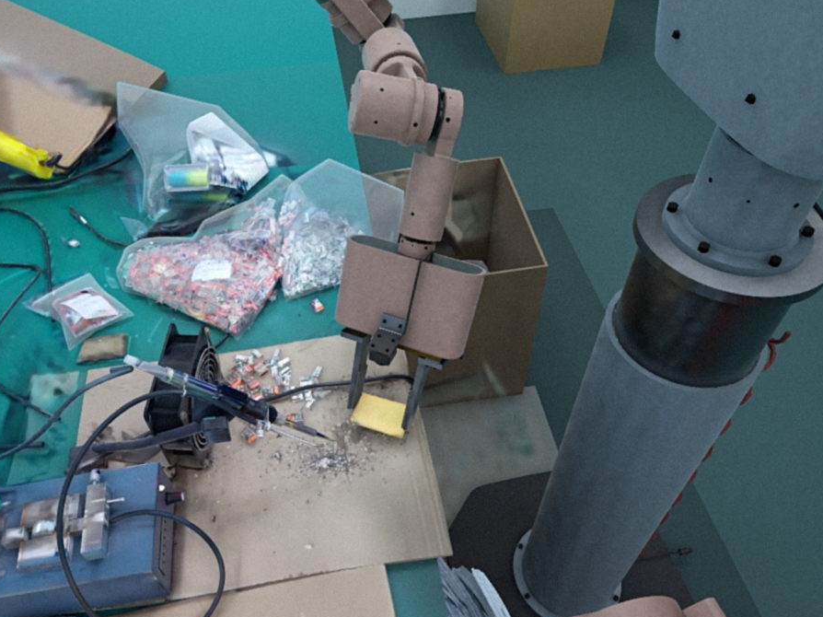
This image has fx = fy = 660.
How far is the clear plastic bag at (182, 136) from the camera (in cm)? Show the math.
Real span ~ 18.1 cm
Endpoints: (134, 152), (234, 119)
Span in pixels = sqrt((234 - 134)**2 + (152 - 119)**2) = 105 px
Depth = focal length * real span / span in pixels = 660 * 18.1 / 105 = 113.8 cm
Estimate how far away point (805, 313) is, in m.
1.82
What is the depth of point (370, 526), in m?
0.68
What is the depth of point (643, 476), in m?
0.85
